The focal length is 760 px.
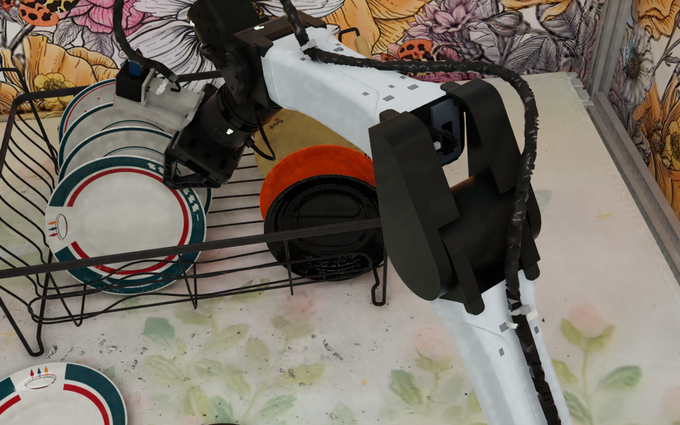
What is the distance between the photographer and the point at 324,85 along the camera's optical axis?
564 mm

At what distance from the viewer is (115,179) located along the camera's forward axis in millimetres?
861

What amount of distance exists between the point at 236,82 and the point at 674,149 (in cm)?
67.1

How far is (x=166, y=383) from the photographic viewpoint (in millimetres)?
825

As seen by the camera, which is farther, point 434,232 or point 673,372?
point 673,372

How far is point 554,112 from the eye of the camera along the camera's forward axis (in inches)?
44.72

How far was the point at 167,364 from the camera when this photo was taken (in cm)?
84.3

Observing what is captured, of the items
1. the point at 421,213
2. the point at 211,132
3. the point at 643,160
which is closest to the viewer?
the point at 421,213

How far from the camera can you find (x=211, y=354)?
0.850m

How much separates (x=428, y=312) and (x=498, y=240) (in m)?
0.388

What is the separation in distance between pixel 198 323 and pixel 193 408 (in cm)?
11.2

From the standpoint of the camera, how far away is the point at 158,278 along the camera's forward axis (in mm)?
913

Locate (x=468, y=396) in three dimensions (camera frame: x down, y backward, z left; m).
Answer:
(0.195, -0.802, -0.136)

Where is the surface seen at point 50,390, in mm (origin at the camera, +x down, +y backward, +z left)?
(192, -817, 313)

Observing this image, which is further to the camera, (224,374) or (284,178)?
(284,178)

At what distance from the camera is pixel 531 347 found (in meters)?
0.507

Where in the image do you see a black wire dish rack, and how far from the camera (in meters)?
[127,256], 0.768 meters

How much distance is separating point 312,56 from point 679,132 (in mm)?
649
